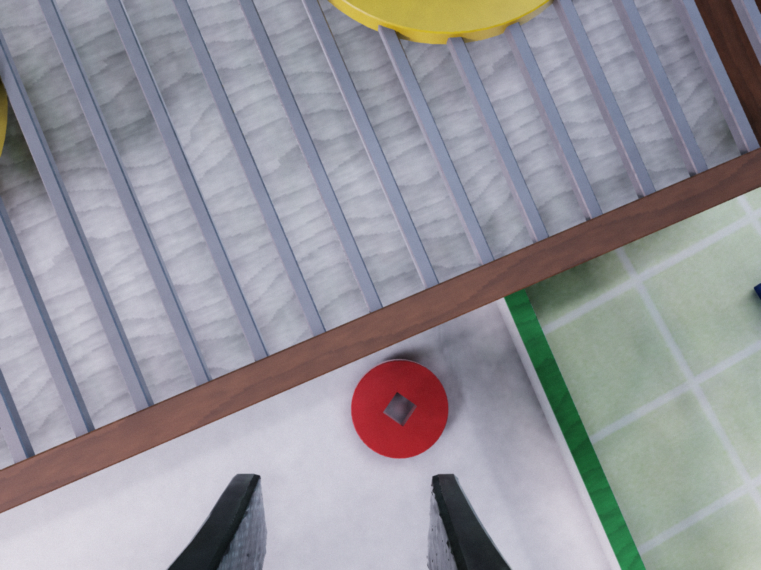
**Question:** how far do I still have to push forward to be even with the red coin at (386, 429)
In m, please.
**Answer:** About 0.039 meters along the axis.

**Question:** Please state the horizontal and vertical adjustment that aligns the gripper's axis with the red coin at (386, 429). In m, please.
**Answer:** Go 0.010 meters to the right and 0.010 meters down.

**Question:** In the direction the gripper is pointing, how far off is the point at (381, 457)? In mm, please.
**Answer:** That'd be 39 millimeters.

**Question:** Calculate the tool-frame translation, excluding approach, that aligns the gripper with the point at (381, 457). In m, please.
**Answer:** The in-plane displacement from the gripper axis to the point at (381, 457) amounts to 0.008 meters to the right and 0.021 meters down.

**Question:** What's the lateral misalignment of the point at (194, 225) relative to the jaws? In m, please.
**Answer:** About 0.041 meters to the left.

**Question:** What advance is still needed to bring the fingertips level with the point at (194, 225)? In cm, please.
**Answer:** Approximately 4.2 centimeters.

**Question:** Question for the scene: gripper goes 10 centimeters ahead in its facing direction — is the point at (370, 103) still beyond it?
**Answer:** No.

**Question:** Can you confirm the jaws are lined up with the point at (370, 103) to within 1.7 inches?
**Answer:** No.

